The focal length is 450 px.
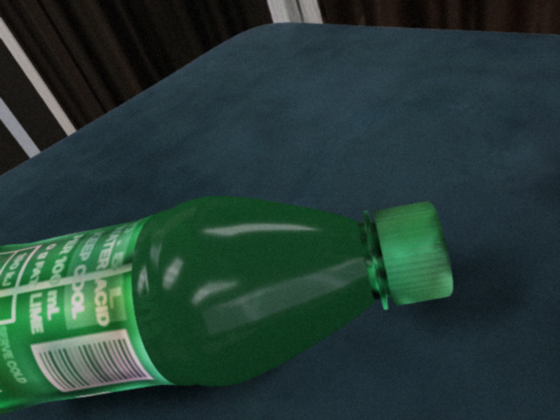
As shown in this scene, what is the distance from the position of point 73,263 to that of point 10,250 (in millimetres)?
36

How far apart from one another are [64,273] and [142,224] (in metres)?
0.028

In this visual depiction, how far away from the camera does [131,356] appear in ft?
0.436

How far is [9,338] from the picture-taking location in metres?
0.138

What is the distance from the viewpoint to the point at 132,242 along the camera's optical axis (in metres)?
0.138

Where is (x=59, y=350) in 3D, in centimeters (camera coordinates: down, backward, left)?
(4.2, -13.6, 6.7)

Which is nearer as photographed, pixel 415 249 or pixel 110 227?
pixel 415 249

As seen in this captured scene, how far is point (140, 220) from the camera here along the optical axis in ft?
0.494

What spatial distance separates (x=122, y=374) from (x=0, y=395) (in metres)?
0.045

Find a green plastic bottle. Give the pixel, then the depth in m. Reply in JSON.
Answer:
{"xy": [207, 328], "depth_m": 0.124}

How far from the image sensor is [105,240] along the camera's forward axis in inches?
5.72

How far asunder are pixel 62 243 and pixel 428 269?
0.118 metres

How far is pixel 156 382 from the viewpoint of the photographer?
14.3cm

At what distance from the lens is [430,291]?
13.1 centimetres

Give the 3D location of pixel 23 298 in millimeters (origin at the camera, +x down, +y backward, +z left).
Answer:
(28, -139, 80)

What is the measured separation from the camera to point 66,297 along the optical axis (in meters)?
0.136
